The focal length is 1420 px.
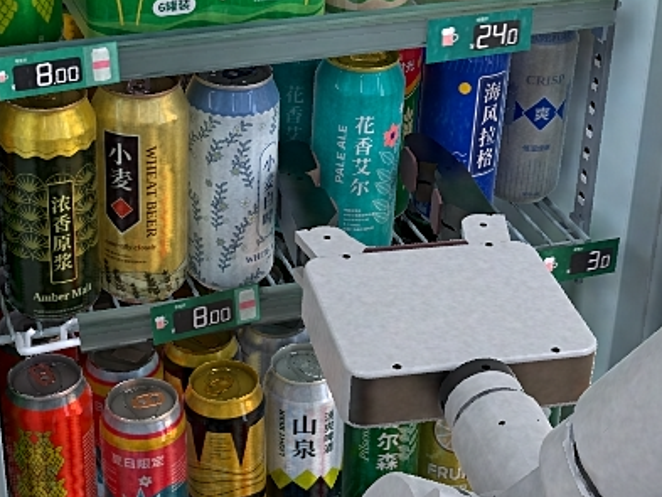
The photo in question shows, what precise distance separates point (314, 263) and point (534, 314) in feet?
0.464

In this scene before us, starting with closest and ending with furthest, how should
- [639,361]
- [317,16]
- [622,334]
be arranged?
1. [639,361]
2. [317,16]
3. [622,334]

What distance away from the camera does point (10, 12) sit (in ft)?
2.866

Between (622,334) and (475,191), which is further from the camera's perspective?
(622,334)

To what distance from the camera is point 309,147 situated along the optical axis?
1.038m

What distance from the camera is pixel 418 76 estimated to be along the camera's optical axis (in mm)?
1080

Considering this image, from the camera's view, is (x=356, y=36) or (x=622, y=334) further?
(x=622, y=334)

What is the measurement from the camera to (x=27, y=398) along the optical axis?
3.429 ft

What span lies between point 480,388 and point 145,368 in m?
0.419

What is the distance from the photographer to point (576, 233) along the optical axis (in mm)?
1152

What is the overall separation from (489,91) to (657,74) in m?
0.126

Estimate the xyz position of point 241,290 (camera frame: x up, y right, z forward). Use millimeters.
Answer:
(-30, -63, 1013)

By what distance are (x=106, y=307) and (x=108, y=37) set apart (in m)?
0.367

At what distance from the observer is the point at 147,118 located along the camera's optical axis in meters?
0.942

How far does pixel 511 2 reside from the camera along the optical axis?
38.57 inches

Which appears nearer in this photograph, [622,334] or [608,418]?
[608,418]

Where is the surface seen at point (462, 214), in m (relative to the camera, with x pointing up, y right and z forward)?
(0.023, 0.090, 0.969)

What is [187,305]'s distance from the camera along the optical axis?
1002 millimetres

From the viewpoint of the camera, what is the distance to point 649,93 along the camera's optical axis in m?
1.050

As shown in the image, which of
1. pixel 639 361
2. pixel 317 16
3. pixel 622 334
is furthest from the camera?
pixel 622 334

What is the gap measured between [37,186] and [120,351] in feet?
0.830

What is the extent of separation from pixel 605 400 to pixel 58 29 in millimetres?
484

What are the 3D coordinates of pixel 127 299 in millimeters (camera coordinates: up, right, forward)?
(-36, -145, 1017)
